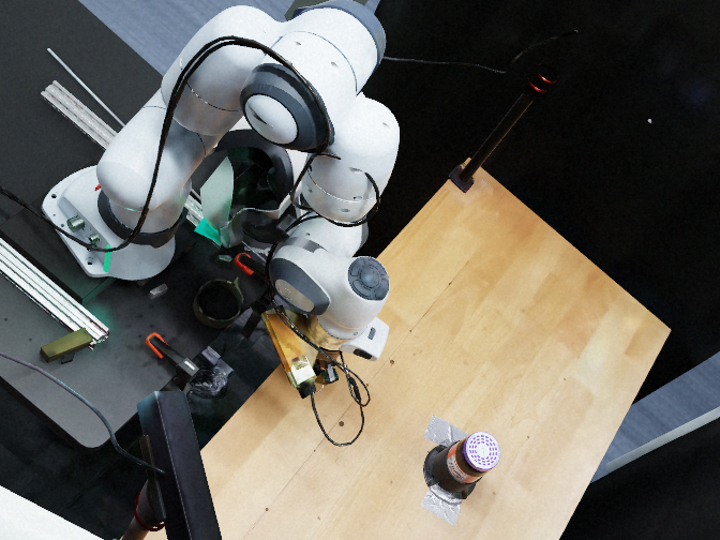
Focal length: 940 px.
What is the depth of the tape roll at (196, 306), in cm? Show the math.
Actual size ~ 8.7 cm
Edge pixels: (193, 307), (243, 299)
Size in the image = sqrt((243 - 193)**2 + (307 - 299)**2) = 51 px
Distance from the camera = focal length * actual size / size in the image = 940 * 8.7 / 51 = 160.4 cm
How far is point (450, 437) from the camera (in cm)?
172.4
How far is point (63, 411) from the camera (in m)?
1.473
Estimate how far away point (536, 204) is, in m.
2.131
